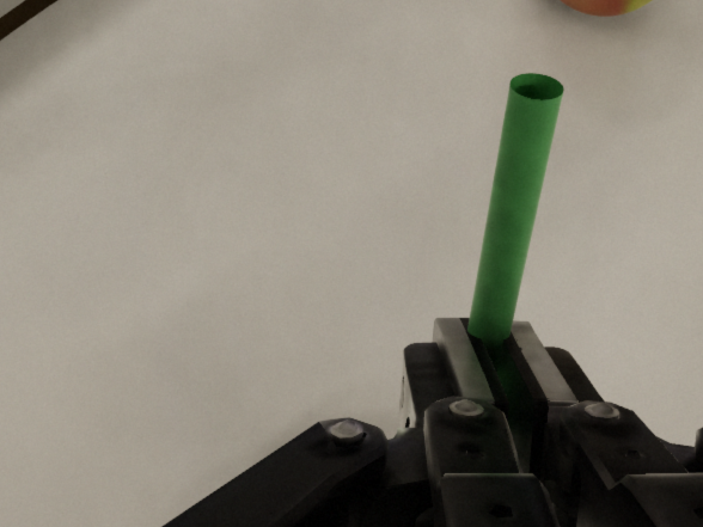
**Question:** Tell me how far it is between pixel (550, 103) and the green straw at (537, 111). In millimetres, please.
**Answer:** 2 millimetres

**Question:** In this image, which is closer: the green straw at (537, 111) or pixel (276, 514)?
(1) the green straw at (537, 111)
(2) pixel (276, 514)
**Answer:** 2

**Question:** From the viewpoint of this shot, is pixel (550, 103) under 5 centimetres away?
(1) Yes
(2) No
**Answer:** 2

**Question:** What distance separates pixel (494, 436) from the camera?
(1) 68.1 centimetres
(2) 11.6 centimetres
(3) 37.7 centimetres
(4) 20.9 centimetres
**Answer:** 2

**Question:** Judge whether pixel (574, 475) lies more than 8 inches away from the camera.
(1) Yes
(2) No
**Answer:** 2

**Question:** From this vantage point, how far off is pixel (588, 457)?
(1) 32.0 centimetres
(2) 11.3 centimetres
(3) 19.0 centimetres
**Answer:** 2

